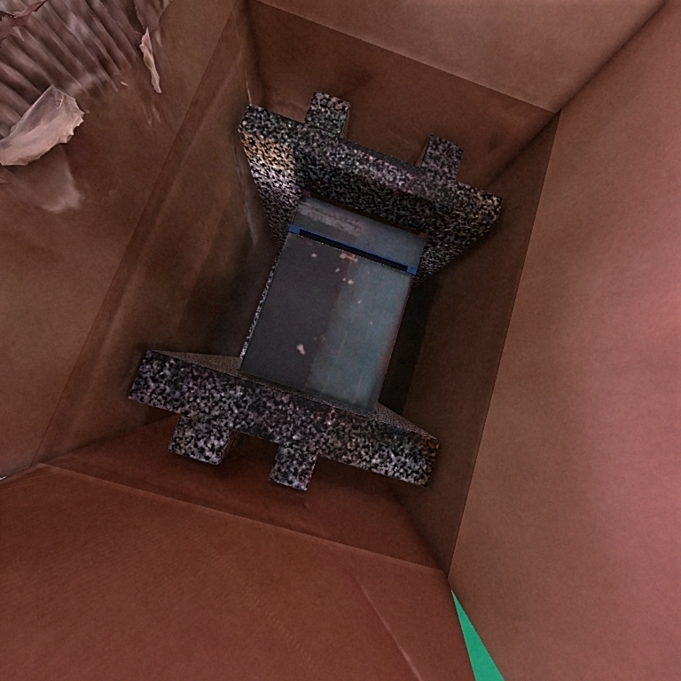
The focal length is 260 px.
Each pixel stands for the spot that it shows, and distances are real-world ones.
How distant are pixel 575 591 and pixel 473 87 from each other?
14.22 inches

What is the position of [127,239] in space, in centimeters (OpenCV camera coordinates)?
(-15.3, -7.2, 18.5)

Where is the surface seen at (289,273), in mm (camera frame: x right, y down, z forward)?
(-62, -81, 314)

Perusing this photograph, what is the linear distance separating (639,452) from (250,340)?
30.4 cm

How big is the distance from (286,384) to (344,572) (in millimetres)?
180

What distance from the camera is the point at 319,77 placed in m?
0.27

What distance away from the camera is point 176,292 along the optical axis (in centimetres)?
25.9

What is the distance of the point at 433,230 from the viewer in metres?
0.32

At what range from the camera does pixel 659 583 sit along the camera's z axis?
0.09m

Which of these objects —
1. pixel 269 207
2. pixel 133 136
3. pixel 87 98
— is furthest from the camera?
pixel 269 207

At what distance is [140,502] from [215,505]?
4.6 centimetres

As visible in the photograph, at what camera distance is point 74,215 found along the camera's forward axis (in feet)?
0.48

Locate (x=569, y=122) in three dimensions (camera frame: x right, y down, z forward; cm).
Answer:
(19.0, -18.1, 21.5)

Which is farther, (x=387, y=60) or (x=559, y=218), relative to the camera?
(x=387, y=60)

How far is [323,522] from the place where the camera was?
0.21 metres

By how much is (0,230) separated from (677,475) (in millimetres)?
295

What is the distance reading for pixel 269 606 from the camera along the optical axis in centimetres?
13.0

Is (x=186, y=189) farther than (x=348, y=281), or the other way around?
(x=348, y=281)

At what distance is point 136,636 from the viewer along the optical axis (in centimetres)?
10.3

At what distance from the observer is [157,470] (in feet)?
0.68

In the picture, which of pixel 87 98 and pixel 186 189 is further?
pixel 186 189

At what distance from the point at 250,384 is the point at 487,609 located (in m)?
0.22

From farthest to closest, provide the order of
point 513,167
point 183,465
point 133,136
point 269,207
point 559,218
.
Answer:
point 269,207, point 513,167, point 183,465, point 559,218, point 133,136
